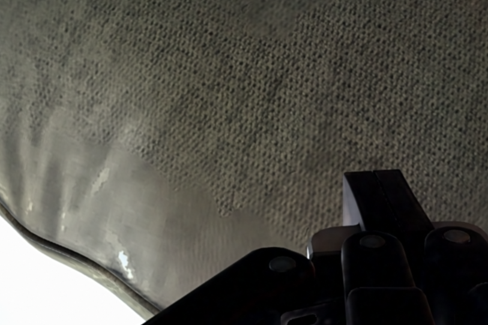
* **TCP aim correction toward the surface at 0,19:** Left: 17.6 centimeters / up: 1.5 centimeters
* **in-hand camera vertical offset from the gripper axis to the surface at 59,1:** Up: 2.6 centimeters
* **the surface at 59,1 side relative to gripper (left/right):** Left
* **the surface at 59,1 approach depth from the jaw tips:** 21.8 centimeters
